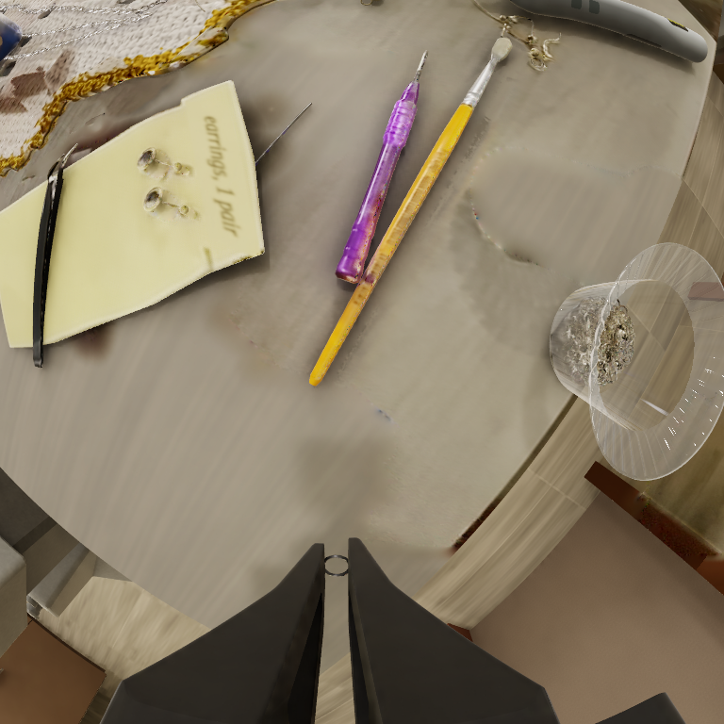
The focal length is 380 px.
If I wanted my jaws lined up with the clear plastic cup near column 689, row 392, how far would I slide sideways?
16.6 centimeters right

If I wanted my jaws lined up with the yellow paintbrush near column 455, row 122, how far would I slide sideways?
5.3 centimeters right

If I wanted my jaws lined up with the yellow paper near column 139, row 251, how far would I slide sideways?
9.7 centimeters left

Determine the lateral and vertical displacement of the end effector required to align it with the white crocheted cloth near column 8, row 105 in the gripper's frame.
22.7 centimeters left, 21.9 centimeters up

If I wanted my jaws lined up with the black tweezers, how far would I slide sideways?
16.3 centimeters left

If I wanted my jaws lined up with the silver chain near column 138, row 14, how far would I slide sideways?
12.1 centimeters left

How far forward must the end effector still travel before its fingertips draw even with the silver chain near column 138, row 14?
8.5 centimeters

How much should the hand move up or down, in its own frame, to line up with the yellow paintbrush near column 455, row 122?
15.4 centimeters up

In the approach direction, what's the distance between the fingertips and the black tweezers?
7.6 centimeters

